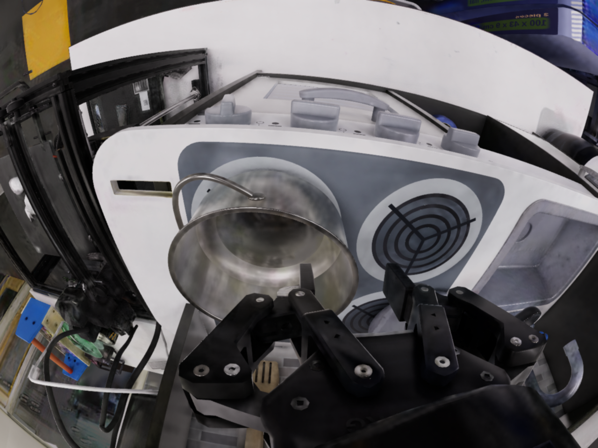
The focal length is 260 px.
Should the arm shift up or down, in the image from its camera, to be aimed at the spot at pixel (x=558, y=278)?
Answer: Down.
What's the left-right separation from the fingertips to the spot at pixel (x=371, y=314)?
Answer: Right by 4.8cm.
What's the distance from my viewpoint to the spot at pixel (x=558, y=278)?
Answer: Approx. 28.2cm.
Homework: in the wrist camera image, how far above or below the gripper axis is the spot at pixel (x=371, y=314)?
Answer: Down by 9.3cm.
